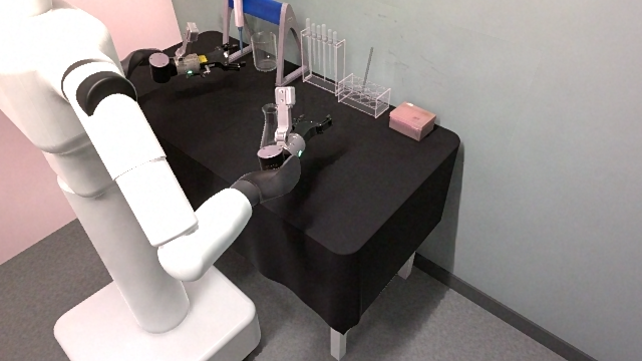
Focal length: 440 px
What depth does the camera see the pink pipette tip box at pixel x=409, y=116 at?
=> 1.32 m
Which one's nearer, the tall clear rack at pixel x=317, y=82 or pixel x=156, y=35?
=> the tall clear rack at pixel x=317, y=82
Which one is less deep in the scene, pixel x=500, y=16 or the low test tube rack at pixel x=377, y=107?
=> pixel x=500, y=16
